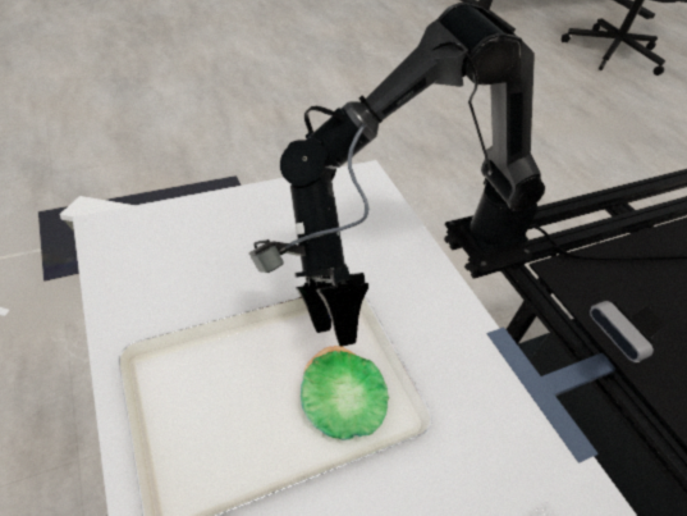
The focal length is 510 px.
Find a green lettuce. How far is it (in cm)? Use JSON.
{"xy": [330, 395], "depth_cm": 67.7}
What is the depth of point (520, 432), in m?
0.691
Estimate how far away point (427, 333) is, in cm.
78.7
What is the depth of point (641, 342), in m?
0.672
